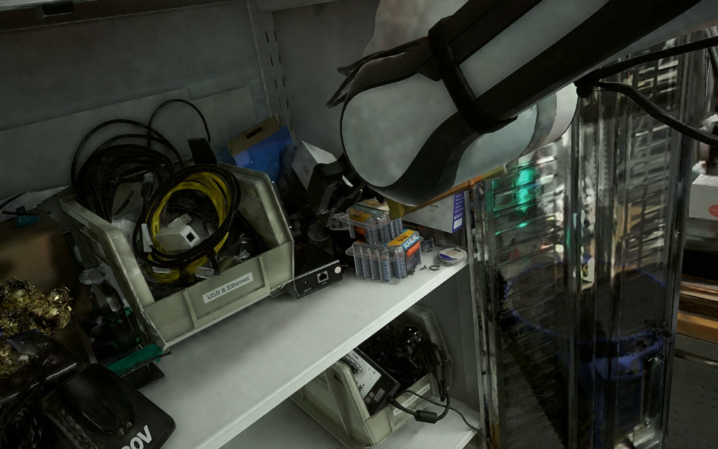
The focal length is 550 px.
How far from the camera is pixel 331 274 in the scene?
76.9 cm

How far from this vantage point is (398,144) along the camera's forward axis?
1.075 ft

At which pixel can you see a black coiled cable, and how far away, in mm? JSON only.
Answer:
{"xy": [142, 248], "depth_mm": 698}

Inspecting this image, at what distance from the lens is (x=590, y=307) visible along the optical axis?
889 mm

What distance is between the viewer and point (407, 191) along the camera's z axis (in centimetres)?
34.7

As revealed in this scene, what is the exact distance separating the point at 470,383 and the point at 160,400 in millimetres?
536

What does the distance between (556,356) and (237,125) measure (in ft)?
2.166

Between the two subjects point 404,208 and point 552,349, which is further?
point 552,349

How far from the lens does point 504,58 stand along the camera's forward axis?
264mm

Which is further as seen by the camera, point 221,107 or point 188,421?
point 221,107

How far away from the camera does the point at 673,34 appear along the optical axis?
0.770ft

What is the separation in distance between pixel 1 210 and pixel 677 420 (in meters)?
1.548

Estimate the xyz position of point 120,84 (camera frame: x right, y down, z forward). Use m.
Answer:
(-0.343, -0.201, 0.784)

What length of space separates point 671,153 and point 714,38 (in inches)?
27.26

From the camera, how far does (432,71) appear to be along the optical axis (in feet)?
0.974

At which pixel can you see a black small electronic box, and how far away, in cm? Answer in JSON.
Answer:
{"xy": [313, 260], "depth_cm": 78.0}

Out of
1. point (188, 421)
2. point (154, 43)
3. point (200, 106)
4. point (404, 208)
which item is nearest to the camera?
point (404, 208)

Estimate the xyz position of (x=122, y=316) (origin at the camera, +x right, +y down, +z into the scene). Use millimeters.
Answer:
(-254, 99, 585)

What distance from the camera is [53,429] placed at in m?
0.499
